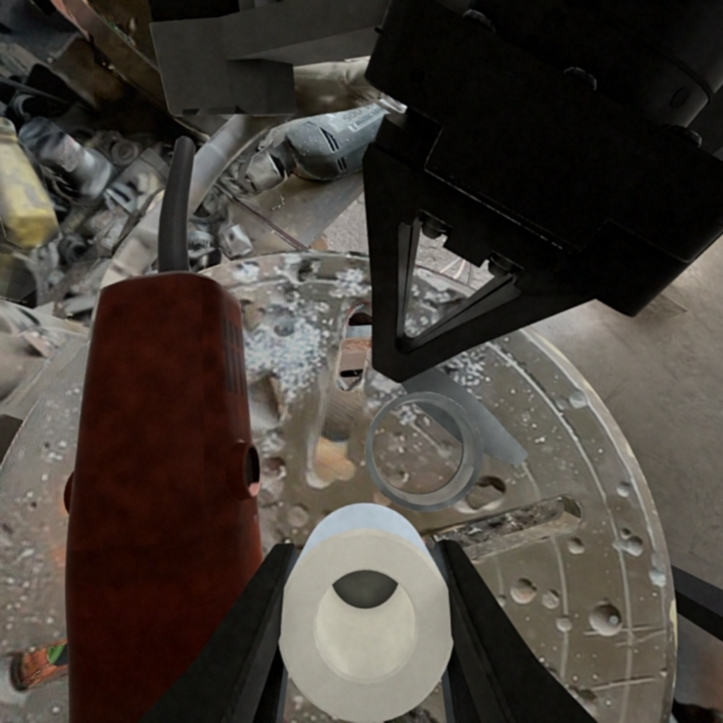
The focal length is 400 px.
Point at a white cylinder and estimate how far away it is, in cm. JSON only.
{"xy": [335, 617], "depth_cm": 9.4}
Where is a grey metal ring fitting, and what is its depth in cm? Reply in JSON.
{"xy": [449, 407], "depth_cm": 13.9}
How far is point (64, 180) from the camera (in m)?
0.499
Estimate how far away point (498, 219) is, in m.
0.096
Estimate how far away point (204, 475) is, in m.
0.118
